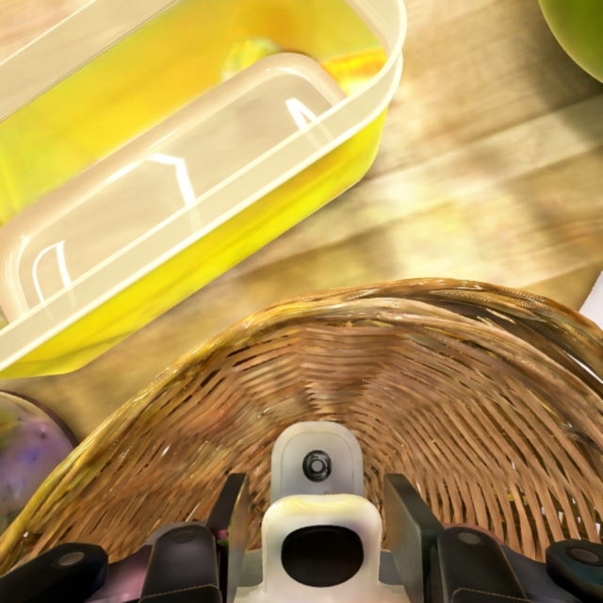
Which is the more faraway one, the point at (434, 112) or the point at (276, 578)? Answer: the point at (434, 112)
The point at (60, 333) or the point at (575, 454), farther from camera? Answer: the point at (60, 333)
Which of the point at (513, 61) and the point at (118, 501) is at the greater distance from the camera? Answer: the point at (513, 61)
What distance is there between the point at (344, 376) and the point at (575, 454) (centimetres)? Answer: 6.4 cm
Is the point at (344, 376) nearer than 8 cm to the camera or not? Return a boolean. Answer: false
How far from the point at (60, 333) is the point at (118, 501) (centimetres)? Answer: 7.0 cm
